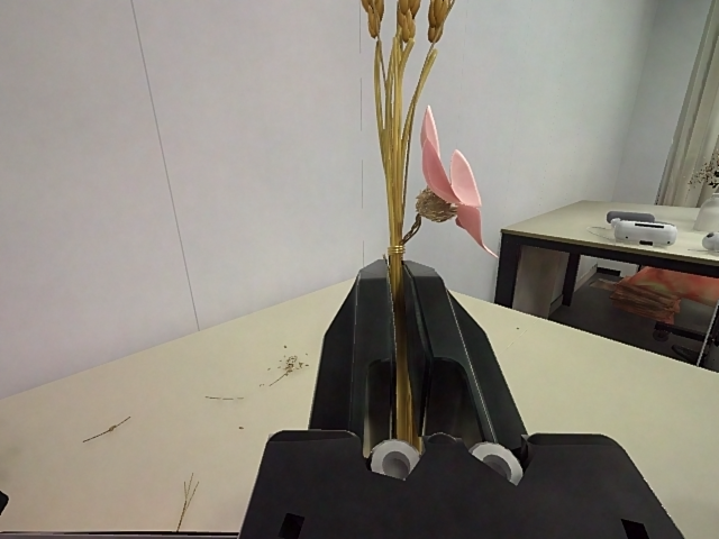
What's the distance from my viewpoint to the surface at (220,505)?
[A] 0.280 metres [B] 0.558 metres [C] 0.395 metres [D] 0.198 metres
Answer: A
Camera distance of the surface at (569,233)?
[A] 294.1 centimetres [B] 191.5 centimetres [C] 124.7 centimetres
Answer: C
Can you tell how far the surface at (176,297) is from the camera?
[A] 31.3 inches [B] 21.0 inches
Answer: B
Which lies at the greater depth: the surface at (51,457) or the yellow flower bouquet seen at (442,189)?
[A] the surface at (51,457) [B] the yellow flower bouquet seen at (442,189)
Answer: A
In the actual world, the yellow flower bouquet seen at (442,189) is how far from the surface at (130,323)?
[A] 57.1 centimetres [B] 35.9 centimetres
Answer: A
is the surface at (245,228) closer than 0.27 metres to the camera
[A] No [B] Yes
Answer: A
